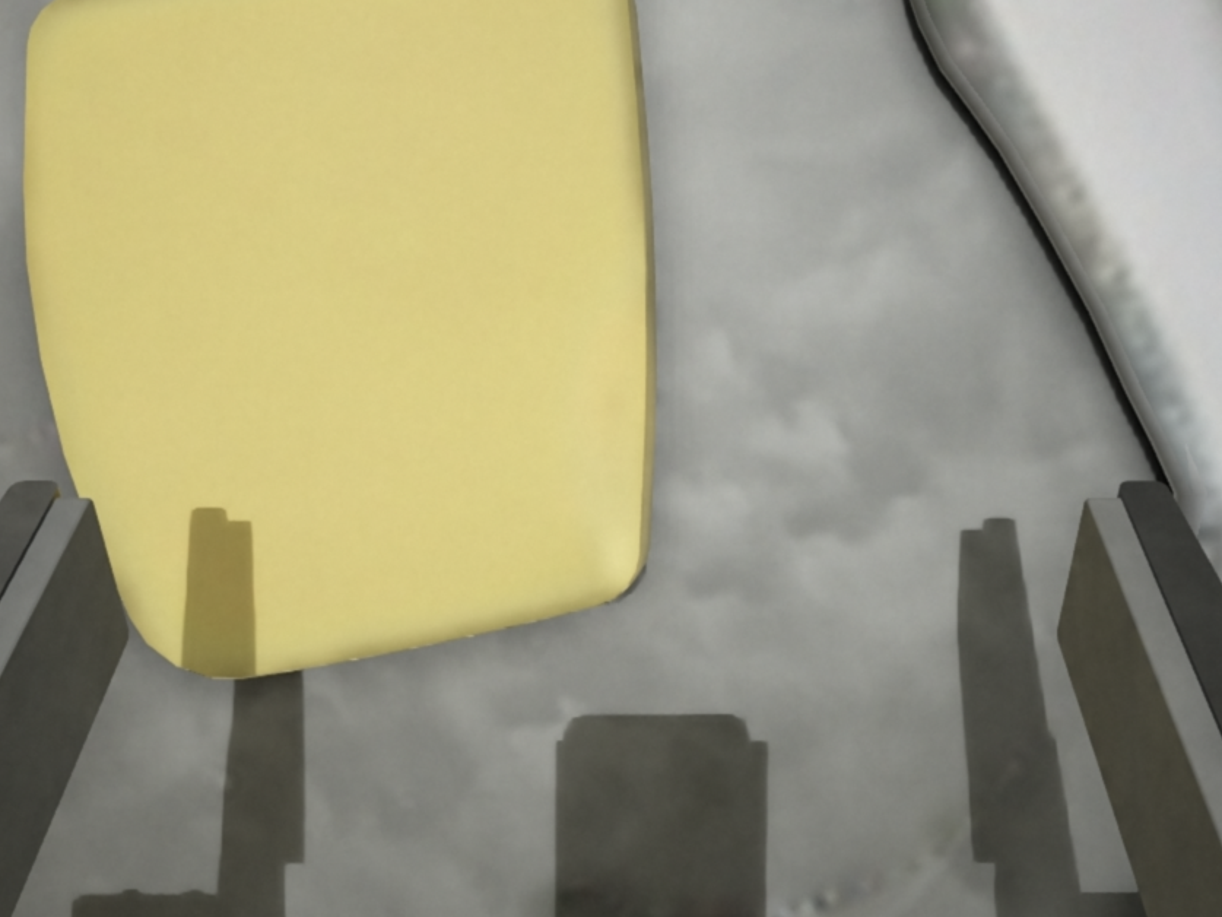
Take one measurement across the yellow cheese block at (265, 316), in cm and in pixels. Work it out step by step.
Real span ≈ 7.6 cm
Edges: (39, 346), (655, 266)
Apparent span = sqrt((655 - 39)^2 + (346 - 266)^2) = 621 px
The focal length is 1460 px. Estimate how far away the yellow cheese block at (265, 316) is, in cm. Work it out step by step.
Distance from the camera = focal length * real span / apparent span = 1460 * 7.6 / 621 = 17.9 cm
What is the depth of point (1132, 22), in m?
0.191
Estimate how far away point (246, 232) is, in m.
0.180
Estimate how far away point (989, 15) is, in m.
0.191
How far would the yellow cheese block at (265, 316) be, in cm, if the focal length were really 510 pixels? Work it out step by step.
Distance from the camera = focal length * real span / apparent span = 510 * 7.6 / 621 = 6.2 cm
